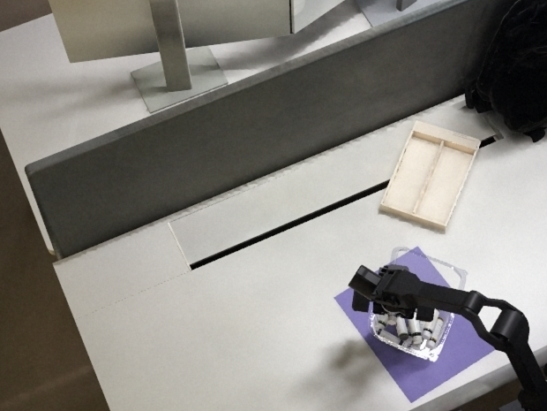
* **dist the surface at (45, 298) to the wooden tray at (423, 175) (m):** 1.4
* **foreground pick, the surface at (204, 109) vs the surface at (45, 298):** surface at (204, 109)
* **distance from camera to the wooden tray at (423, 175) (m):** 2.7
